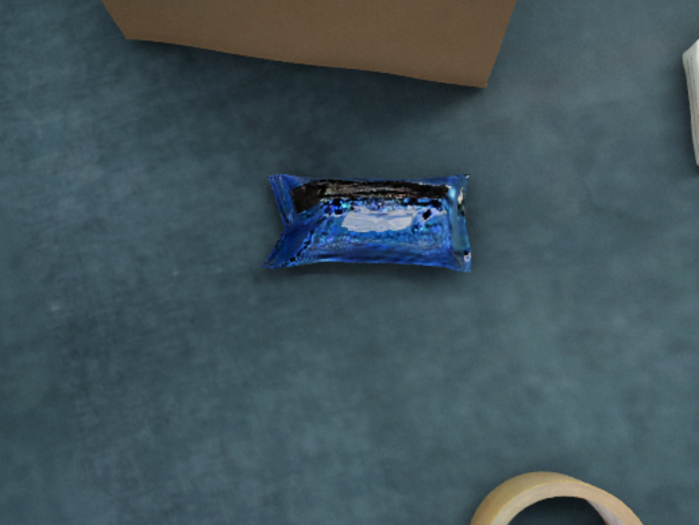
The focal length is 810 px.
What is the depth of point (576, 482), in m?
0.408
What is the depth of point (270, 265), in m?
0.468
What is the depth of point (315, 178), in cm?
47.6
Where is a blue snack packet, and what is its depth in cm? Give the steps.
Location: (348, 230)
Edges: (283, 222), (465, 222)
Size in pixels = 465 − 283 = 182 px
Physical size ≈ 10.8 cm
Distance = focal length × physical size ÷ size in pixels = 810 × 10.8 ÷ 182 = 48.1 cm
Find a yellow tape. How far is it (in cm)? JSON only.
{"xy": [489, 513], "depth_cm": 42.1}
